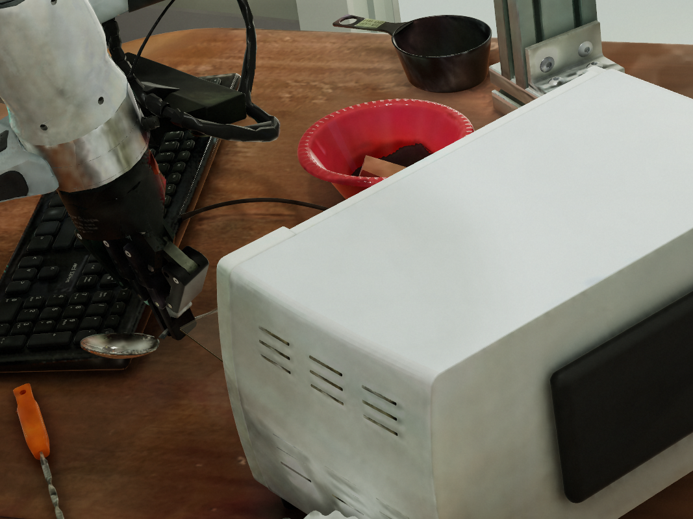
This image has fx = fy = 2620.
Q1. How far does the spatula @ column 29, row 404 lie from the point of view of this shot (m)?
A1. 1.96 m

Q2. How distant is the silver spoon @ column 95, row 344 from the spatula @ column 29, row 404 (m)?
A2. 0.07 m

Q3. Could you estimate how far the black measuring cup @ column 457, row 50 is from the camera (m)?
A3. 2.38 m

Q4. how far away is the silver spoon @ column 95, row 344 from the camera in this shot
I need it in m.
A4. 1.97 m

Q5. What's the distance from my viewpoint to pixel column 53, row 387 (m)?
A5. 2.00 m

Q6. Find the depth of pixel column 404, row 70. I need it in m.
A6. 2.35 m

Q7. Looking at this photo, would you say pixel column 560, row 503 is nearer to the camera than pixel column 176, row 322? Reply YES or NO.
A7. YES

Q8. What is the depth value of pixel column 268, row 465 (m)?
A8. 1.78 m

